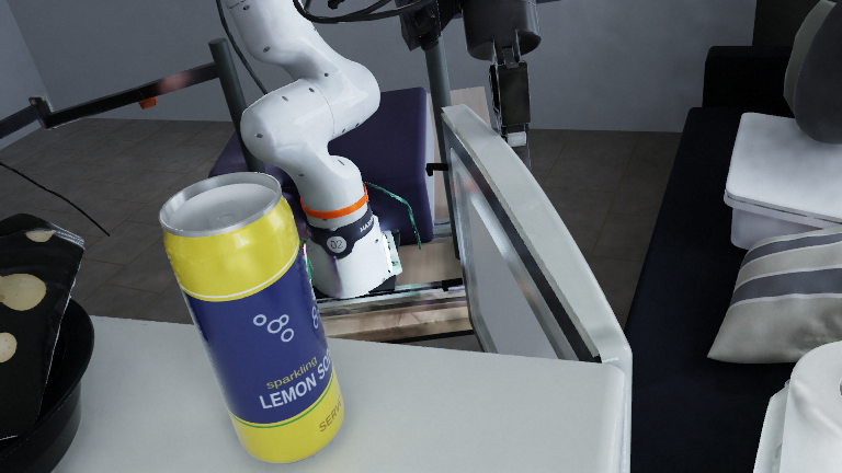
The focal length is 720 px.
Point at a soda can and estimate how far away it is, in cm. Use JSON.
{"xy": [225, 253], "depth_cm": 30.5}
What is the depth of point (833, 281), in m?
1.352
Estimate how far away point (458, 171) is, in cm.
73.3
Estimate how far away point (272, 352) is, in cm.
33.5
